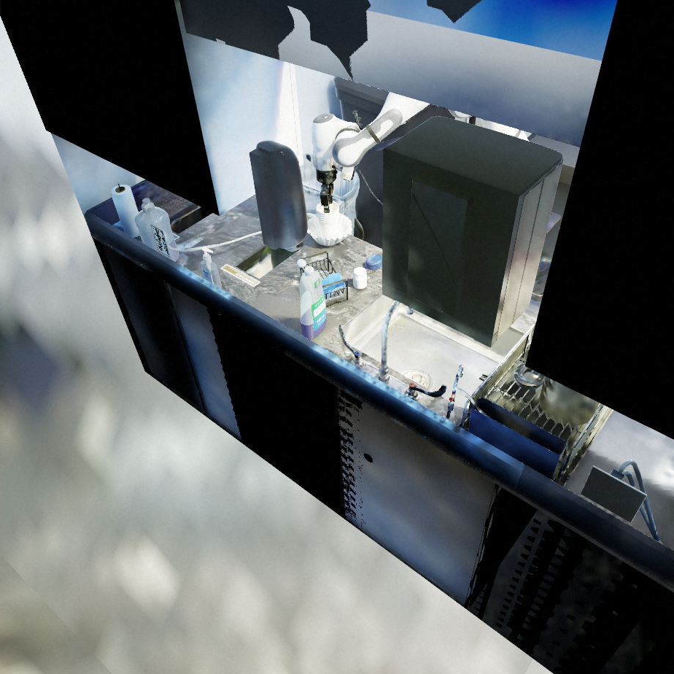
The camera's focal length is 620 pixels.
depth to the clear dish soap bottle @ (312,284) - 1.89 m
closer to viewer point (43,120) vs point (232,166) - point (232,166)
more distant of point (326,359) / point (78,158) - point (78,158)
nearer to lens (point (372,511) / point (669,354)) - point (669,354)
point (518,438) depth estimate - 1.53 m
